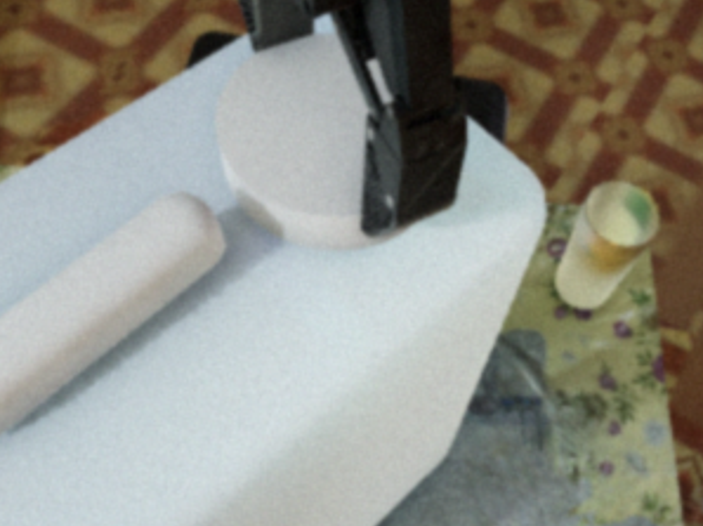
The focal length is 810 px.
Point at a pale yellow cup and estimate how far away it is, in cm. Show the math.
Position in the image: (626, 234)
Opposite edges: (575, 224), (632, 266)
Apparent size = √((632 - 575)² + (266 - 224)²) = 71 px
True size ≈ 6.1 cm
Distance = focal length · true size / apparent size = 810 · 6.1 / 71 = 69.6 cm
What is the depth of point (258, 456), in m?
0.302
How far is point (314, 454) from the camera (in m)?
0.338
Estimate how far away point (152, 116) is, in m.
0.353
